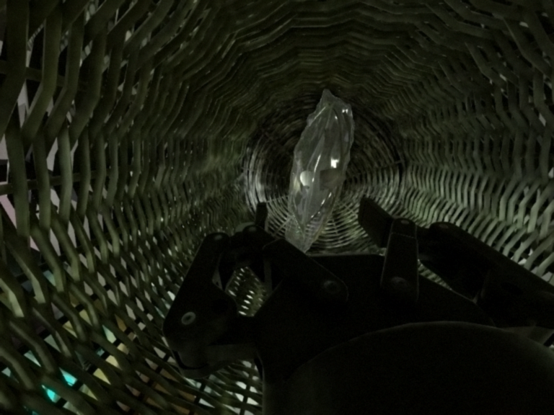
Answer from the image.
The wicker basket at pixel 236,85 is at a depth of 12.1 centimetres.
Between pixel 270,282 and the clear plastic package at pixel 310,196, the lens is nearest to pixel 270,282.
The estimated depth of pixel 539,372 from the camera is 3.3 centimetres.
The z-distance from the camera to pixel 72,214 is 7.7 centimetres.
